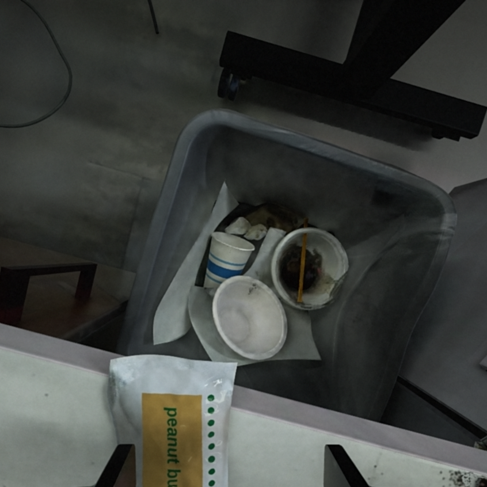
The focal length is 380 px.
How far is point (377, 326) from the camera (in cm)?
55.9
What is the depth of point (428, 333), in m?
0.613
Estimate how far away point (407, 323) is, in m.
0.531
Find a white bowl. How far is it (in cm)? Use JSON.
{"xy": [250, 337], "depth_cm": 71.5}
